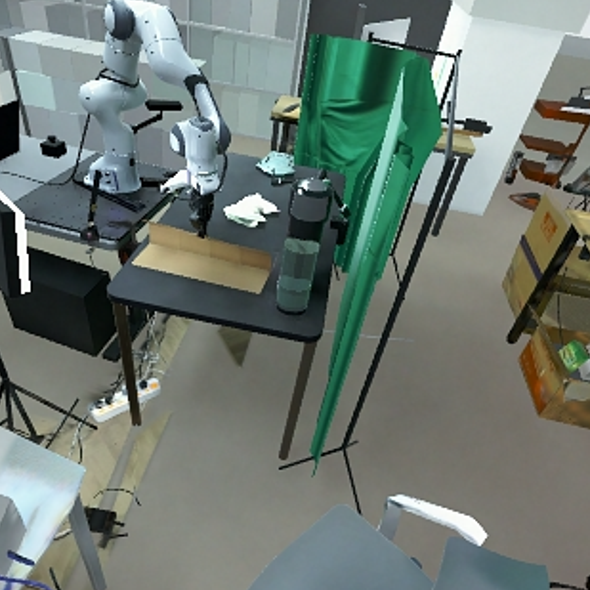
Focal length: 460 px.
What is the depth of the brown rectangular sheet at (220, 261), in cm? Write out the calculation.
Physical span ~ 45.1 cm
Edge pixels: (149, 244), (270, 273)
Span in the image = sqrt((270 - 149)**2 + (273 - 244)**2) = 124 px
Depth = focal length * physical span / span in the image = 460 * 45.1 / 124 = 167.3 cm
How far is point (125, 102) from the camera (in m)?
1.648
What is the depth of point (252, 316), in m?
1.428
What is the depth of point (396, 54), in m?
2.136
